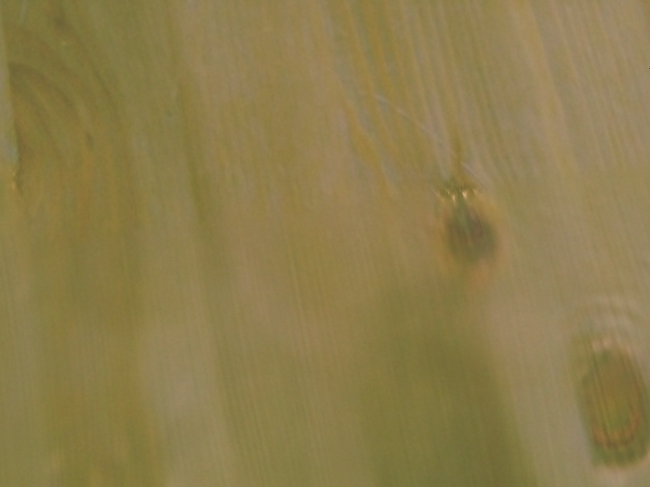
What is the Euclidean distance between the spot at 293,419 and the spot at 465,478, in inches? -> About 1.9 in
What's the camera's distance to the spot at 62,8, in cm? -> About 18.7 cm
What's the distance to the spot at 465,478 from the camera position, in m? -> About 0.166 m
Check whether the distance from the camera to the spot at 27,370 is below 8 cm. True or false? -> False
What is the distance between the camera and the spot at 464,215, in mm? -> About 177 mm
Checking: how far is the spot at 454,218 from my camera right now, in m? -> About 0.177 m
